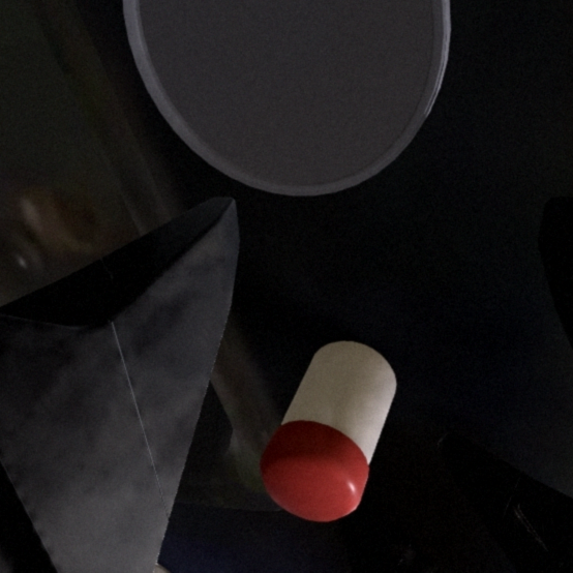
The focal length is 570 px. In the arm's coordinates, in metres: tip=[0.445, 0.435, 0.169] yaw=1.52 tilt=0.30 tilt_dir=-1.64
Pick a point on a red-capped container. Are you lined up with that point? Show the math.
Red-capped container: at (305, 484)
Going straight down, the gripper lands at: (455, 91)
Error right in the image ≈ -0.032 m
Error up in the image ≈ -0.129 m
Image right, in the arm's axes = (cos(yaw), sin(yaw)) = (cos(1.52), sin(1.52)) = (0.051, 0.999)
Image up, in the arm's axes = (-sin(yaw), cos(yaw)) = (-0.999, 0.051)
Move = error right × image right + error up × image up = -0.032 × (0.051, 0.999) + (-0.129) × (-0.999, 0.051) = (0.127, -0.039) m
Target = tip + move = (0.445, 0.435) + (0.127, -0.039) = (0.572, 0.396) m
Distance to move = √(0.127² + (-0.039)²) = 0.133 m
Lined up (within 0.02 m)? 0.133 ≥ 0.02, so no
